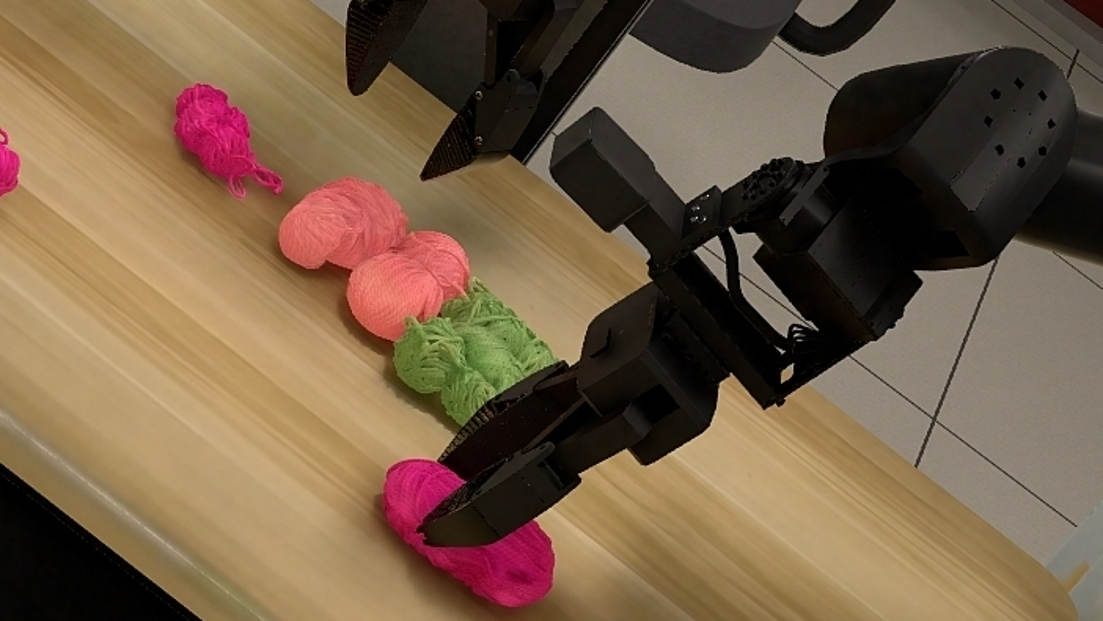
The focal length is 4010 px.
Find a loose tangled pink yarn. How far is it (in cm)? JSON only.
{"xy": [205, 110], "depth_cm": 226.7}
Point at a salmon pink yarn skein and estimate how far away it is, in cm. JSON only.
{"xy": [337, 230], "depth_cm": 222.4}
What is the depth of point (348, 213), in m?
2.24
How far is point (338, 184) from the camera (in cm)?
226.0
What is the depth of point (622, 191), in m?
1.97
